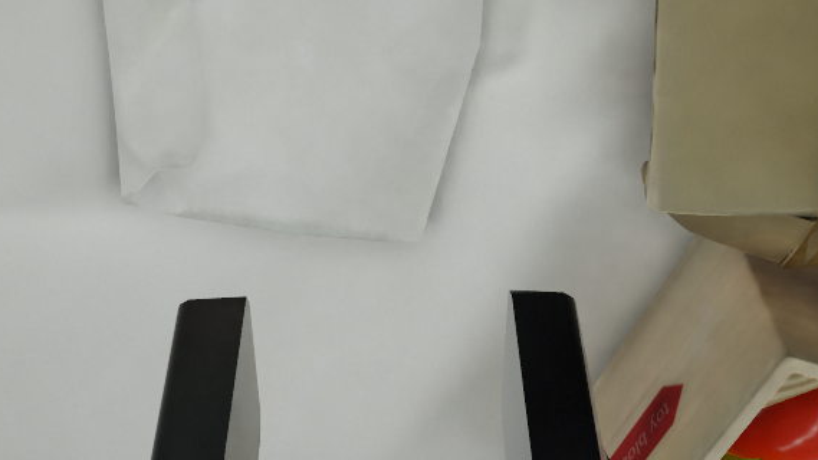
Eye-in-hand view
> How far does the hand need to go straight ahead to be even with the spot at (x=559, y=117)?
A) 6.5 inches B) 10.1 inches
A) 6.5 inches
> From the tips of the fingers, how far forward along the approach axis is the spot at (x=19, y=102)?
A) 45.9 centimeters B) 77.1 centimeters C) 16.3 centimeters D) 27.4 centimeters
C) 16.3 centimeters
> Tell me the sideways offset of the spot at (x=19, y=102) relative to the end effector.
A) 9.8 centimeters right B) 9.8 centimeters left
B) 9.8 centimeters left
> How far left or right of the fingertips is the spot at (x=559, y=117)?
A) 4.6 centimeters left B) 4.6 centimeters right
B) 4.6 centimeters right
